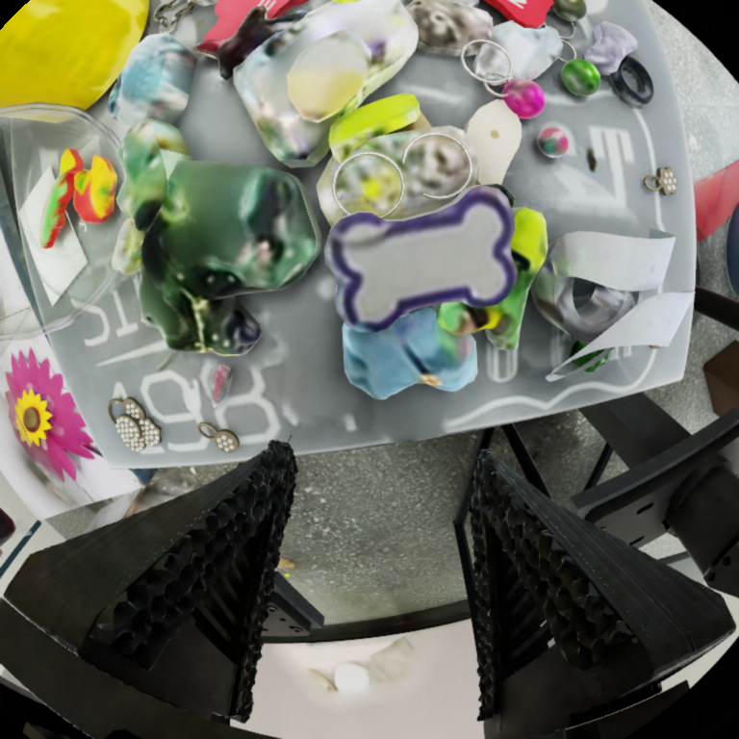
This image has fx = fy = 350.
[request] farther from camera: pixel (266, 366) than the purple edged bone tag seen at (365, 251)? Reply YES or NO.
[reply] YES.
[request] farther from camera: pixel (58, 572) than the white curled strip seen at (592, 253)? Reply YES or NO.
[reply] NO.
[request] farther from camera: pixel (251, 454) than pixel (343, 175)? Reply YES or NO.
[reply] YES.
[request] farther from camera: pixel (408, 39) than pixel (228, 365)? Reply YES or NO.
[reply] NO.
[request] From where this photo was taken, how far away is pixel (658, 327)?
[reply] The camera is 75 mm from pixel (658, 327).
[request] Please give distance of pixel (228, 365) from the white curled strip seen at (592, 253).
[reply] Estimated: 141 mm.
